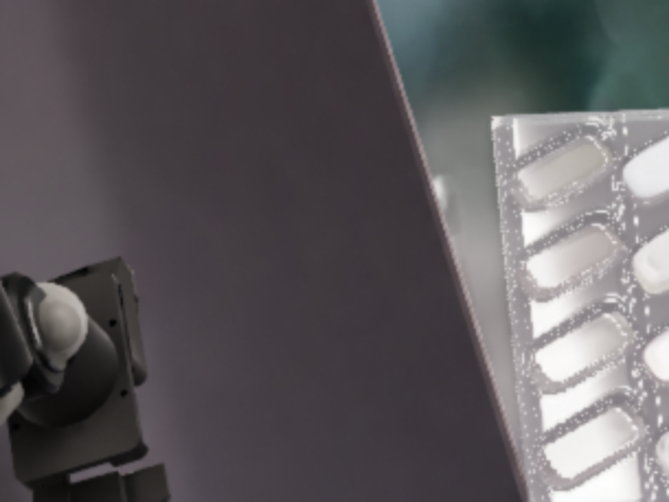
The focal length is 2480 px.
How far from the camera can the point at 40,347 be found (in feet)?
3.666

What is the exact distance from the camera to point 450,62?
1627 millimetres

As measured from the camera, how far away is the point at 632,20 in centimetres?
164.3

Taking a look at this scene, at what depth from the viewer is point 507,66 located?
162.7 centimetres

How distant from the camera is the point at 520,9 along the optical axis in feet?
5.400

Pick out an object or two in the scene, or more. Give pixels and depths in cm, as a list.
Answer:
- clear plastic tray [564, 202]: 156.0 cm
